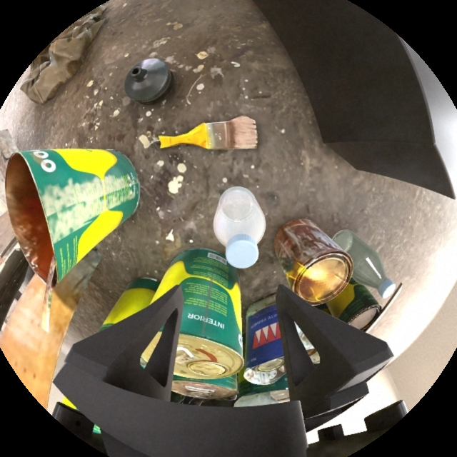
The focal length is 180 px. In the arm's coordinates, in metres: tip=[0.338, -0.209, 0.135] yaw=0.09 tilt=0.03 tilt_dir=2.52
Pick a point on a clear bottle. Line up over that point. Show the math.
Clear bottle: at (249, 216)
Where the gripper would land: (230, 249)
Gap right in the picture ≈ 0.019 m
Gap up in the picture ≈ 0.015 m
Picture right, in the arm's axes = (cos(yaw), sin(yaw)) = (cos(0.09), sin(0.09)) = (0.996, 0.090)
Picture up, in the arm's axes = (-sin(yaw), cos(yaw)) = (-0.090, 0.996)
Move = gap right × picture right + gap up × picture up = 0.019 × (0.996, 0.090) + 0.015 × (-0.090, 0.996) = (0.018, 0.017) m
Goal = tip + move = (0.338, -0.209) + (0.018, 0.017) = (0.356, -0.192) m
Distance to move = √(0.018² + 0.017²) = 0.025 m
Lined up before the move (within 0.02 m)? 0.025 ≥ 0.02, so no
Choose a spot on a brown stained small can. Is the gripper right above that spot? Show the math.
Brown stained small can: at (293, 245)
Where the gripper would land: (230, 249)
Gap right in the picture ≈ 0.099 m
Gap up in the picture ≈ -0.052 m (as if seen from straight overhead; perspective puts the point's pixel above the landing spot)
Picture right, in the arm's axes = (cos(yaw), sin(yaw)) = (cos(0.09), sin(0.09)) = (0.996, 0.090)
Picture up, in the arm's axes = (-sin(yaw), cos(yaw)) = (-0.090, 0.996)
Move = gap right × picture right + gap up × picture up = 0.099 × (0.996, 0.090) + (-0.052) × (-0.090, 0.996) = (0.103, -0.043) m
Goal = tip + move = (0.338, -0.209) + (0.103, -0.043) = (0.441, -0.252) m
Distance to move = √(0.103² + (-0.043)²) = 0.112 m
Lined up (within 0.02 m)? 0.112 ≥ 0.02, so no
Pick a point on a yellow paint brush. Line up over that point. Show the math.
Yellow paint brush: at (246, 131)
Where the gripper would land: (230, 249)
Gap right in the picture ≈ 0.023 m
Gap up in the picture ≈ 0.124 m
Picture right, in the arm's axes = (cos(yaw), sin(yaw)) = (cos(0.09), sin(0.09)) = (0.996, 0.090)
Picture up, in the arm's axes = (-sin(yaw), cos(yaw)) = (-0.090, 0.996)
Move = gap right × picture right + gap up × picture up = 0.023 × (0.996, 0.090) + 0.124 × (-0.090, 0.996) = (0.012, 0.126) m
Goal = tip + move = (0.338, -0.209) + (0.012, 0.126) = (0.350, -0.083) m
Distance to move = √(0.012² + 0.126²) = 0.127 m
Lined up before the move (within 0.02 m)? 0.127 ≥ 0.02, so no
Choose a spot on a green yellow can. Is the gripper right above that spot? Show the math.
Green yellow can: at (52, 219)
Where the gripper would land: (230, 249)
Gap right in the picture ≈ -0.190 m
Gap up in the picture ≈ 0.040 m
Picture right, in the arm's axes = (cos(yaw), sin(yaw)) = (cos(0.09), sin(0.09)) = (0.996, 0.090)
Picture up, in the arm's axes = (-sin(yaw), cos(yaw)) = (-0.090, 0.996)
Move = gap right × picture right + gap up × picture up = -0.190 × (0.996, 0.090) + 0.040 × (-0.090, 0.996) = (-0.193, 0.023) m
Goal = tip + move = (0.338, -0.209) + (-0.193, 0.023) = (0.145, -0.186) m
Distance to move = √((-0.193)² + 0.023²) = 0.194 m
Lined up (within 0.02 m)? 0.194 ≥ 0.02, so no
